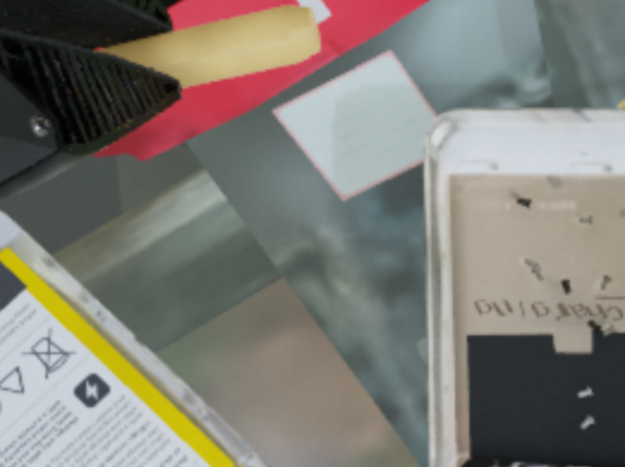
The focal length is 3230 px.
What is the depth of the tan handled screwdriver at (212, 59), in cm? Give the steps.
True size ≈ 1.3 cm
Edges: (204, 24), (217, 80)
Size in pixels = √((217 - 204)² + (80 - 24)²) = 57 px
Distance from the camera = focal length · true size / size in pixels = 3230 · 1.3 / 57 = 73.7 cm
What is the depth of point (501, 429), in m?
0.840
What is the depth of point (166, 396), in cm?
84.5
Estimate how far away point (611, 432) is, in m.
0.839
